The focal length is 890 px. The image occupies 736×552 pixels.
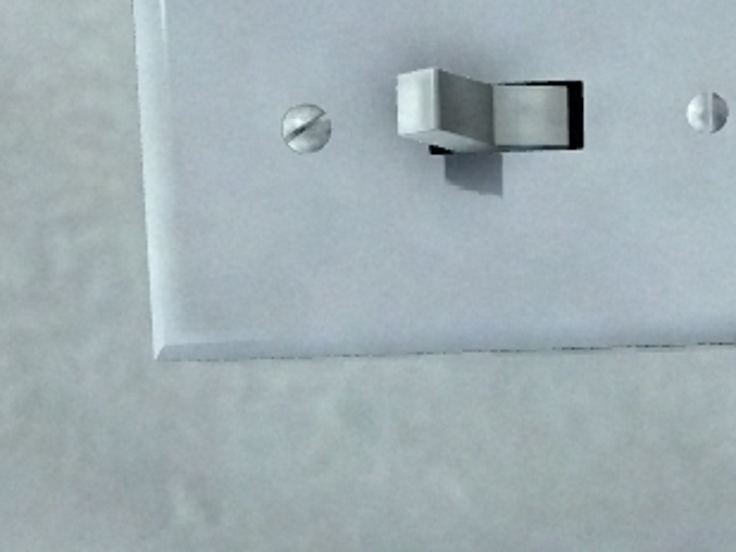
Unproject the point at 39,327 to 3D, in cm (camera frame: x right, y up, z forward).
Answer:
(-5.2, -0.9, 15.1)

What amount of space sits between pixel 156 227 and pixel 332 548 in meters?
0.06

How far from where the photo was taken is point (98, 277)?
0.15 metres

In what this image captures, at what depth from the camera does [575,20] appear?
0.14 metres

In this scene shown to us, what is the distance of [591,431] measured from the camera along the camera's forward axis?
0.14 metres

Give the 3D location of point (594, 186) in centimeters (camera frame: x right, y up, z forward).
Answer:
(3.4, 1.4, 13.5)

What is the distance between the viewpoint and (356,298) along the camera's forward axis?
140mm

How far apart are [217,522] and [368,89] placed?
0.07 m

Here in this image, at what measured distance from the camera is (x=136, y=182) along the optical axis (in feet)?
0.49

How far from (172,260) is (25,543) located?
0.05m

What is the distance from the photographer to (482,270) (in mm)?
137

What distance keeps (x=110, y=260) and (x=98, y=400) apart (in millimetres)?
23

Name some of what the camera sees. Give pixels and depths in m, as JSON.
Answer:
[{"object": "light switch", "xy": [496, 124], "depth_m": 0.136}]

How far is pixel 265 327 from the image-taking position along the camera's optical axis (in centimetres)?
14.2

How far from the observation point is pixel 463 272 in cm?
13.8
